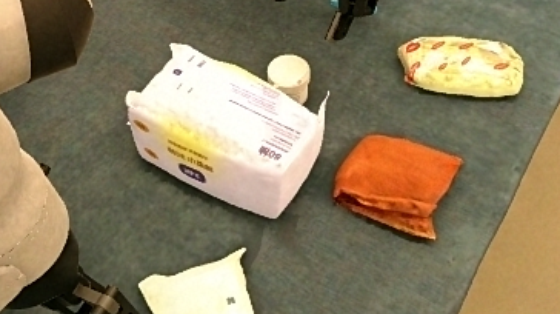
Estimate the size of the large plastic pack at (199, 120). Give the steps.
Actual span: about 21.9 cm
Edge pixels: (127, 92), (312, 165)
Span in pixels = sqrt((312 - 127)^2 + (165 - 92)^2) = 199 px
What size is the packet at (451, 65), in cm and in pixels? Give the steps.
Actual span: about 15.5 cm
Edge pixels: (401, 60), (522, 72)
Span in pixels = sqrt((522 - 401)^2 + (72 - 60)^2) = 122 px
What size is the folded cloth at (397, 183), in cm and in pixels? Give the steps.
Actual span: about 11.7 cm
Edge pixels: (343, 164), (441, 198)
Span in pixels = sqrt((441 - 343)^2 + (198 - 164)^2) = 104 px
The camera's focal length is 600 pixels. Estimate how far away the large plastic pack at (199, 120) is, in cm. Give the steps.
Distance = focal length * actual span / span in pixels = 600 * 21.9 / 199 = 66.0 cm
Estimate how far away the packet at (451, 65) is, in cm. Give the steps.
Distance = focal length * actual span / span in pixels = 600 * 15.5 / 122 = 76.2 cm
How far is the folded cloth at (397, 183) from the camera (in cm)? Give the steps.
Distance = focal length * actual span / span in pixels = 600 * 11.7 / 104 = 67.5 cm
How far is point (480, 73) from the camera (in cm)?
75.8
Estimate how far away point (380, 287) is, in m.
0.642
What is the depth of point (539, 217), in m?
1.522
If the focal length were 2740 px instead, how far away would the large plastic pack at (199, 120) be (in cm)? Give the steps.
Distance = focal length * actual span / span in pixels = 2740 * 21.9 / 199 = 301.5 cm
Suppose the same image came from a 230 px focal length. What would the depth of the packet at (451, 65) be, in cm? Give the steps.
Distance = focal length * actual span / span in pixels = 230 * 15.5 / 122 = 29.2 cm
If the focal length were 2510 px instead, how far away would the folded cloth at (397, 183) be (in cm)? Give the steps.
Distance = focal length * actual span / span in pixels = 2510 * 11.7 / 104 = 282.4 cm
